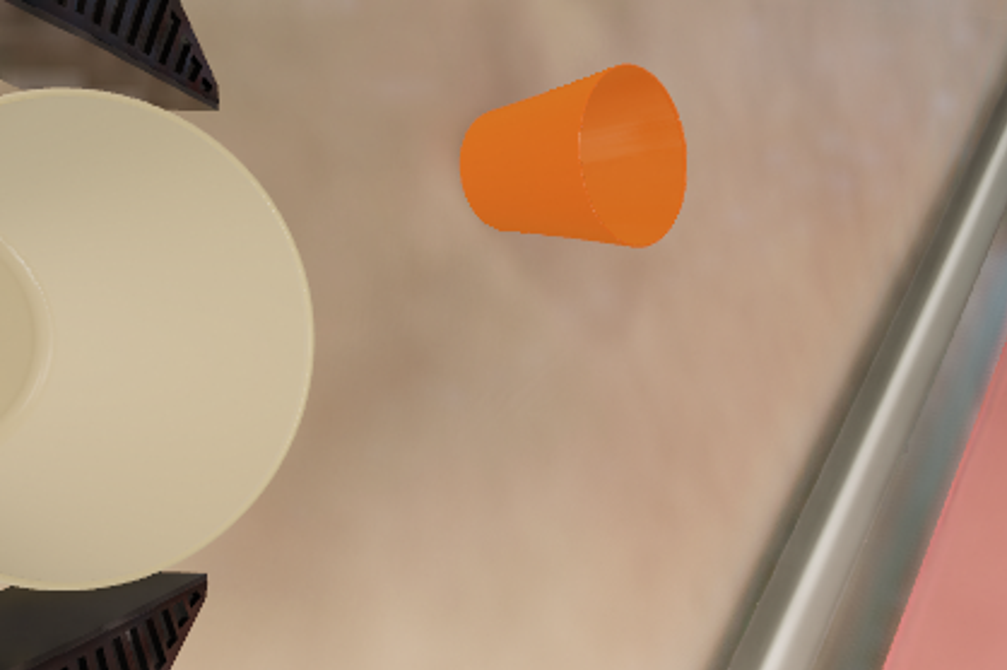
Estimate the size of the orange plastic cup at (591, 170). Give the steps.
True size: about 10.4 cm
Endpoints: (475, 212), (683, 137)
Size in the image = sqrt((683 - 475)^2 + (212 - 137)^2) = 221 px
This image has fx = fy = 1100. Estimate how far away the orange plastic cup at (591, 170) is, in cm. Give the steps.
Depth = focal length * true size / size in the image = 1100 * 10.4 / 221 = 51.8 cm
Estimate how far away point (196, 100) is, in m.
0.18
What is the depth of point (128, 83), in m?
0.17
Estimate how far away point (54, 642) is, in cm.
14.7
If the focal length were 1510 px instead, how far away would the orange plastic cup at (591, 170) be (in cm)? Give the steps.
Depth = focal length * true size / size in the image = 1510 * 10.4 / 221 = 71.1 cm
